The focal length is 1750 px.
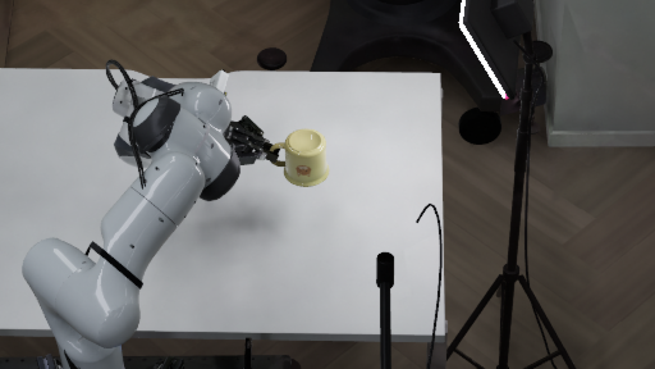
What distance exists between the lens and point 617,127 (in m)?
4.889

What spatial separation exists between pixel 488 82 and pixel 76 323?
2.058 metres

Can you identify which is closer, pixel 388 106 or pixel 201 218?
pixel 201 218

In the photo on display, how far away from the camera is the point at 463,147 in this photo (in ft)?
16.204

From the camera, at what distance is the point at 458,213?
4757mm

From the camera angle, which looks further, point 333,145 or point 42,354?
point 42,354

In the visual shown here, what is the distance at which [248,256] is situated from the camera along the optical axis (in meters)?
3.661

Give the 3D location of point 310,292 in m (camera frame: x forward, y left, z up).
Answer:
(3.586, 0.035, -0.221)

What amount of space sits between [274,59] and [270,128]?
33.86 inches

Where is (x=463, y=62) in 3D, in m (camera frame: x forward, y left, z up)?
(4.836, -0.375, 0.337)

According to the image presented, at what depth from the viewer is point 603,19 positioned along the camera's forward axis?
4.621 meters

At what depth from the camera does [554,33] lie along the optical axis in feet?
15.908

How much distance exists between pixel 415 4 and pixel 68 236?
1607 millimetres

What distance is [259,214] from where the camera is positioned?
3.750 meters

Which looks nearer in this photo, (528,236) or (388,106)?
(388,106)

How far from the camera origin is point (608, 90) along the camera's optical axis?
188.72 inches

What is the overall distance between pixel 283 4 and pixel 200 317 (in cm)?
204.7
